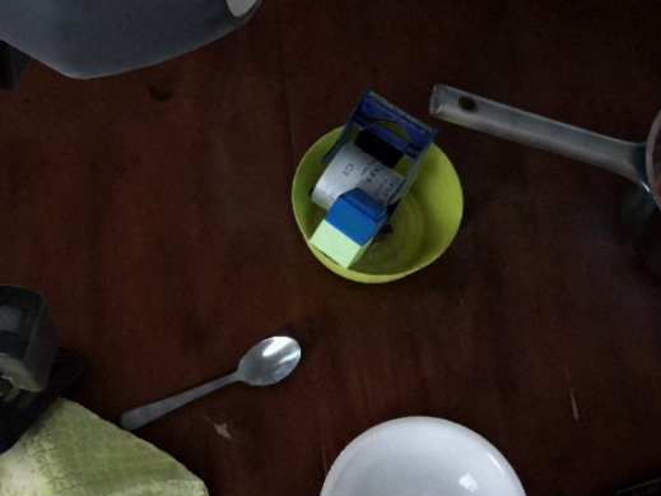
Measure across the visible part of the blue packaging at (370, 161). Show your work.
Real size: about 6.1 cm
Opposite edges: (336, 141), (410, 185)
Size in the image = sqrt((410 - 336)^2 + (185 - 141)^2) = 86 px
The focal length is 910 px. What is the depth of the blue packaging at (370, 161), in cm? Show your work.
Distance from the camera = focal length * real size / size in the image = 910 * 6.1 / 86 = 64.5 cm
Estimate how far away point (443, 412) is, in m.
0.639
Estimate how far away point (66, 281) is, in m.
0.661
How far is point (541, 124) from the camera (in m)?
0.609
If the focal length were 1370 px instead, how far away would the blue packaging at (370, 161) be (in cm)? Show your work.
Distance from the camera = focal length * real size / size in the image = 1370 * 6.1 / 86 = 97.2 cm
